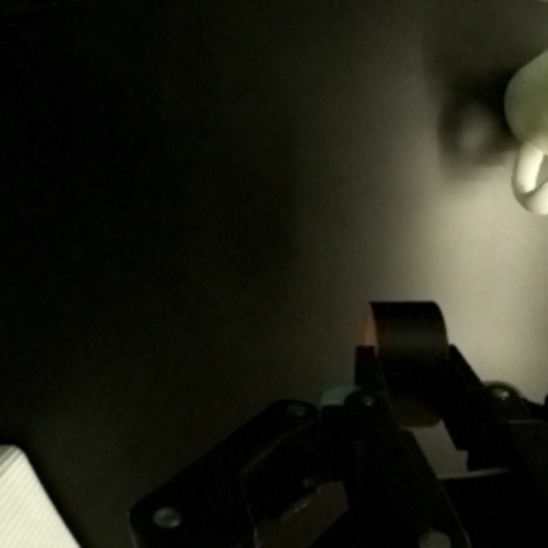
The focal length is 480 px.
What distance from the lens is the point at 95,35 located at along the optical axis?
11.01 inches

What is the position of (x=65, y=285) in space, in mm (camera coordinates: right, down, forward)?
(-152, 10, 328)

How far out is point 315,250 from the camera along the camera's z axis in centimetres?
30.7

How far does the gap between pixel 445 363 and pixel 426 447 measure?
0.752 ft

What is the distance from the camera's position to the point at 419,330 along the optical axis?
0.154 m

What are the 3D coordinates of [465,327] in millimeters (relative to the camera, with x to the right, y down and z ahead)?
(132, 39, 314)

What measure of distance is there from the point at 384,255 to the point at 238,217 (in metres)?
0.098

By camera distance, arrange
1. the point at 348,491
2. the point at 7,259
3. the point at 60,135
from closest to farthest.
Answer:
1. the point at 348,491
2. the point at 60,135
3. the point at 7,259

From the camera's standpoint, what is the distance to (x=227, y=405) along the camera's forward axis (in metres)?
0.343

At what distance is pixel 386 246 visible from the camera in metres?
0.303

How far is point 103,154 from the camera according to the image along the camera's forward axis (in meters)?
0.301

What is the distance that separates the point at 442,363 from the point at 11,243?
310mm

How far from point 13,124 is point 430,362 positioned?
0.313 metres

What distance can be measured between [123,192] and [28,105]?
98mm

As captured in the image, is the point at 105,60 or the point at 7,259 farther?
the point at 7,259

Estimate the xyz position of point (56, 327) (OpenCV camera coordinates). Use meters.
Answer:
(-0.164, 0.042, 0.337)

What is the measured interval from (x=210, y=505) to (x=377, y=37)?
10.87 inches

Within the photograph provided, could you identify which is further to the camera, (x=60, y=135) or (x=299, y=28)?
(x=60, y=135)

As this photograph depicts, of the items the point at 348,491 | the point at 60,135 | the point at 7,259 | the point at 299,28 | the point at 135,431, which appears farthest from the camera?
the point at 135,431

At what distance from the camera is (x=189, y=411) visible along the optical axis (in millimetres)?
346

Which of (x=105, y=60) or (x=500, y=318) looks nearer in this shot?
(x=105, y=60)

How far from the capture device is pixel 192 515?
7.9cm

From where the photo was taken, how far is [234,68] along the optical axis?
0.280 meters
